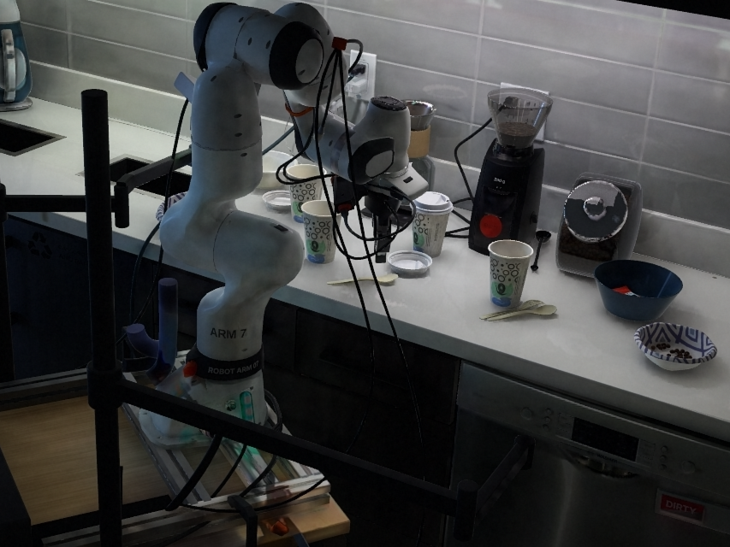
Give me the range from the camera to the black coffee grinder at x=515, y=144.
8.4 ft.
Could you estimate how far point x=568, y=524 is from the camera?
7.5 ft.
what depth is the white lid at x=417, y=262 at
8.4 ft.
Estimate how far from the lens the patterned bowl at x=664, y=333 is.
7.6 ft.
